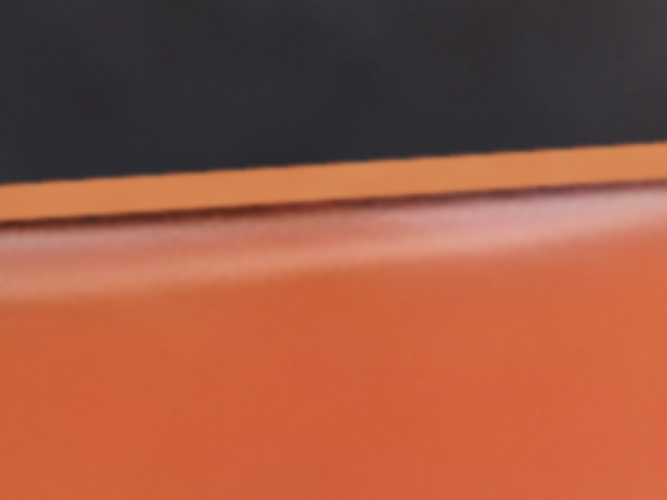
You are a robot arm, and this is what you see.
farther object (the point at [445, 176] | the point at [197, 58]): The point at [197, 58]
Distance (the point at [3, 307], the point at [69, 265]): 5 millimeters
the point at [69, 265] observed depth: 128 millimeters
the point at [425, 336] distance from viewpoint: 129 millimeters
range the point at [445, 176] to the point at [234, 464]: 23 millimeters
